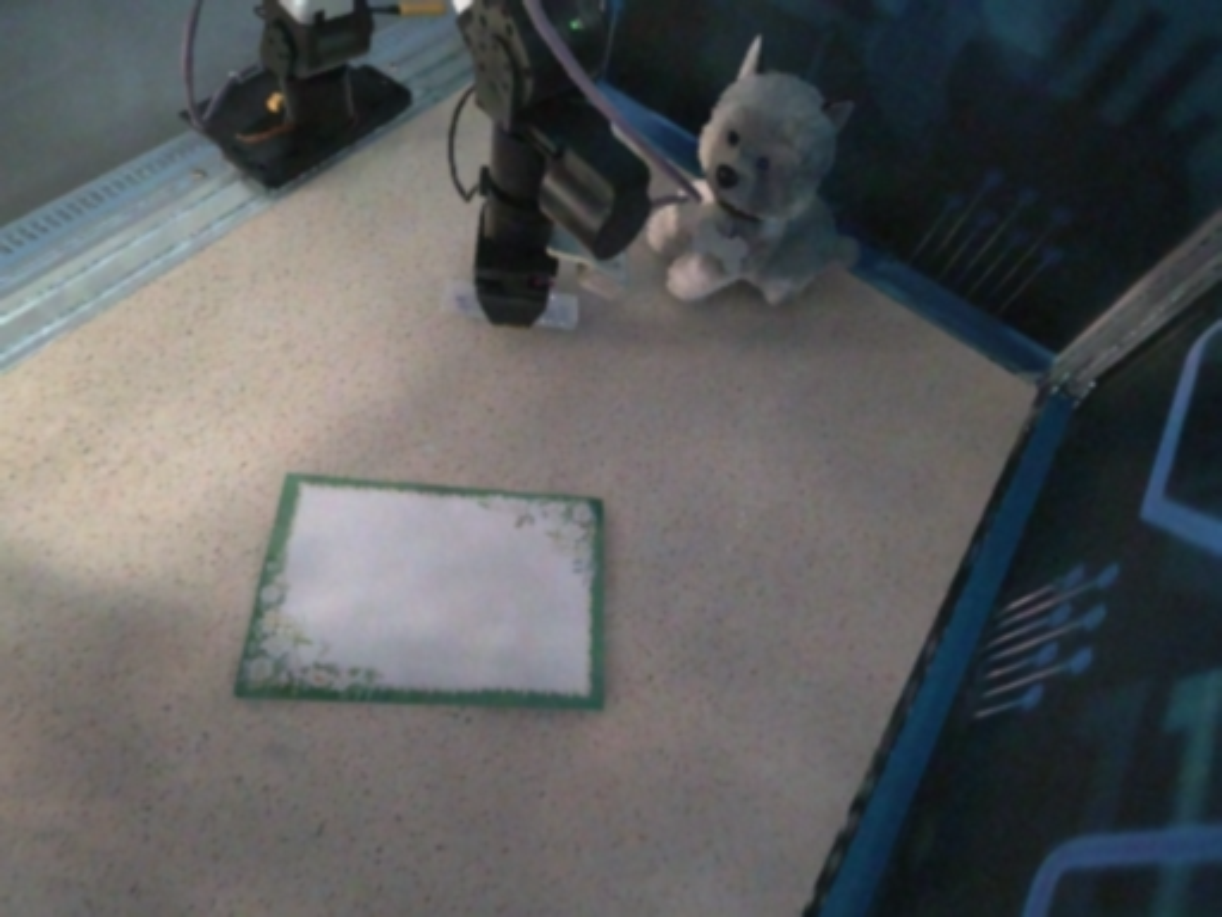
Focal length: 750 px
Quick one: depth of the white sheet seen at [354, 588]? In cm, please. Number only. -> 54.7
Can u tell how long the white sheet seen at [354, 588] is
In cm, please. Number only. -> 25.0
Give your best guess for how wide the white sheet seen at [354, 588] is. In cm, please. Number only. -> 16.8
